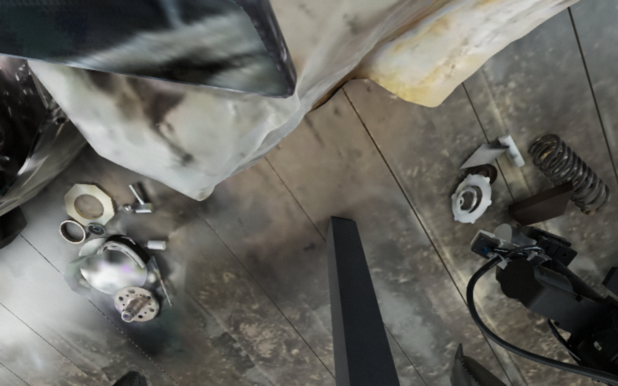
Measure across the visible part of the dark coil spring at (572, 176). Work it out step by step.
Real size ≈ 17.4 cm
Edges: (536, 140), (604, 208)
Apparent size = sqrt((604 - 536)^2 + (208 - 140)^2) = 96 px
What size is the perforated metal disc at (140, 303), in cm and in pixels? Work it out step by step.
Real size ≈ 10.1 cm
Edges: (115, 305), (158, 302)
Apparent size = sqrt((158 - 115)^2 + (305 - 302)^2) = 43 px
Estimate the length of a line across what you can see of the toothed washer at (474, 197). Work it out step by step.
Real size ≈ 7.0 cm
Edges: (452, 199), (490, 197)
Apparent size = sqrt((490 - 452)^2 + (199 - 197)^2) = 38 px
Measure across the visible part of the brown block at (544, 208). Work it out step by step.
Real size ≈ 5.4 cm
Edges: (538, 193), (549, 219)
Apparent size = sqrt((549 - 538)^2 + (219 - 193)^2) = 28 px
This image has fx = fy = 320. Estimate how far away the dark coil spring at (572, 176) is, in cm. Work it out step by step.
Depth = focal length * real size / apparent size = 320 * 17.4 / 96 = 58.0 cm
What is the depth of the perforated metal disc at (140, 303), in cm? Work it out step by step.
Depth = focal length * real size / apparent size = 320 * 10.1 / 43 = 75.2 cm
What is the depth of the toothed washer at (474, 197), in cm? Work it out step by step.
Depth = focal length * real size / apparent size = 320 * 7.0 / 38 = 58.9 cm
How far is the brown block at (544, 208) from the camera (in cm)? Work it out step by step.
Depth = focal length * real size / apparent size = 320 * 5.4 / 28 = 61.7 cm
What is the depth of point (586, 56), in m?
0.547
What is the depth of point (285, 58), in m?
0.121
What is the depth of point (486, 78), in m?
0.561
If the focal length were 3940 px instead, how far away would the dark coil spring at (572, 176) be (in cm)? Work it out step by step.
Depth = focal length * real size / apparent size = 3940 * 17.4 / 96 = 714.1 cm
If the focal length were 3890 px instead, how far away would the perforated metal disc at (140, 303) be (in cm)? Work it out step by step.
Depth = focal length * real size / apparent size = 3890 * 10.1 / 43 = 913.7 cm
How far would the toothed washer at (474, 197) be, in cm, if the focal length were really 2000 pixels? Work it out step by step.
Depth = focal length * real size / apparent size = 2000 * 7.0 / 38 = 368.4 cm
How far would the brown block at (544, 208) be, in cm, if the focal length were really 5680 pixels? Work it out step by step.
Depth = focal length * real size / apparent size = 5680 * 5.4 / 28 = 1095.4 cm
